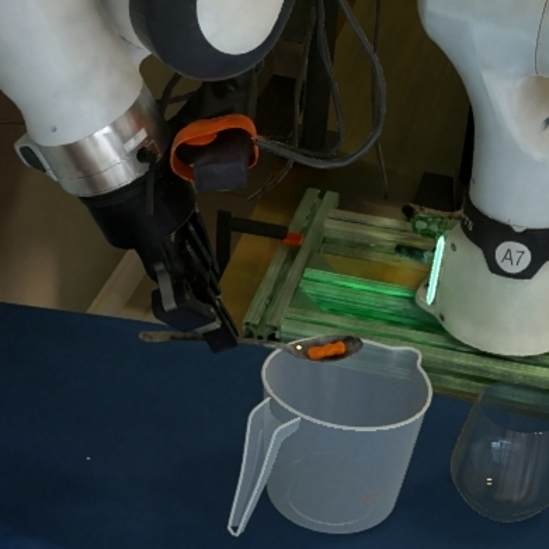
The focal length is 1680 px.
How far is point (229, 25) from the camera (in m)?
1.069
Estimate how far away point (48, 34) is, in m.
1.098
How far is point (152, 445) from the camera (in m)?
1.418
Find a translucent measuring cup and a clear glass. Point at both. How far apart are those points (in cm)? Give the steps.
Translucent measuring cup: pixel (347, 455), depth: about 129.1 cm
Clear glass: pixel (521, 466), depth: about 133.5 cm
Gap across the image: about 13.8 cm
Depth gap = 133.5 - 129.1 = 4.4 cm
Total distance = sqrt(gap across the image^2 + depth gap^2) = sqrt(13.8^2 + 4.4^2) = 14.5 cm
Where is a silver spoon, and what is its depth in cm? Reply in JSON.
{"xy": [302, 351], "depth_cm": 132.2}
